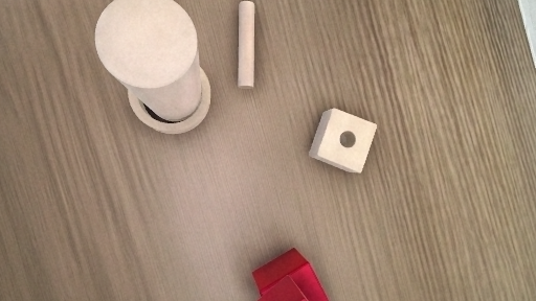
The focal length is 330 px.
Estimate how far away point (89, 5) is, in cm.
18.4
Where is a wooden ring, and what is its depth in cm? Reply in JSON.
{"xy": [188, 122], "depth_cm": 17.5}
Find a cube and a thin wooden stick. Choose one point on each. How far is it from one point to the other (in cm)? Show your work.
Cube: pixel (345, 143), depth ≈ 20.4 cm
Thin wooden stick: pixel (243, 46), depth ≈ 19.0 cm
Offset across the image ≈ 8.2 cm
Depth offset = 20.4 - 19.0 = 1.4 cm
Straight-line distance = √(offset across the image² + depth offset²) = √(8.2² + 1.4²) = 8.3 cm
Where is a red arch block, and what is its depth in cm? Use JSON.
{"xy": [267, 276], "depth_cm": 17.9}
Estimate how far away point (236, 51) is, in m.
0.198
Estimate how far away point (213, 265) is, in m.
0.193
